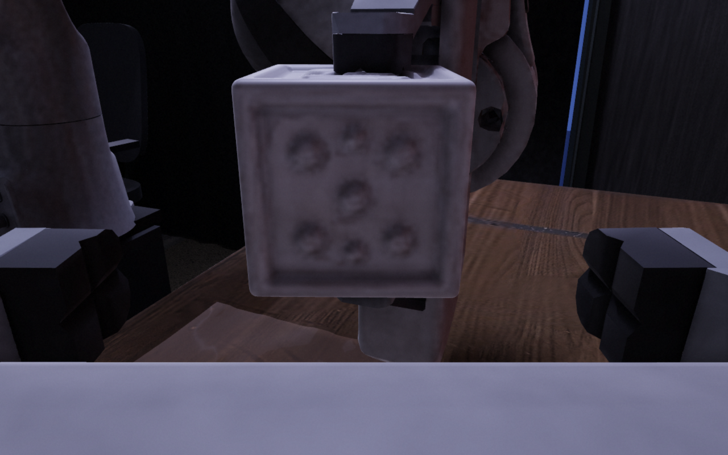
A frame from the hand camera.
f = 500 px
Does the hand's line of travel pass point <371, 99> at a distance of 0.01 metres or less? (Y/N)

N.

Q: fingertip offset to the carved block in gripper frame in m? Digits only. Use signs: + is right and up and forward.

0.007, 0.000, 0.031

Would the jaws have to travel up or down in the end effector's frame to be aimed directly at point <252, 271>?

down

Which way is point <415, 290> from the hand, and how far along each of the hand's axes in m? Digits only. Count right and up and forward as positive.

0.014, -0.021, 0.029

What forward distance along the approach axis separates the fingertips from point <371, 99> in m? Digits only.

0.029

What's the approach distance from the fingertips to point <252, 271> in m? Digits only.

0.029

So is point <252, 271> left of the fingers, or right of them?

left

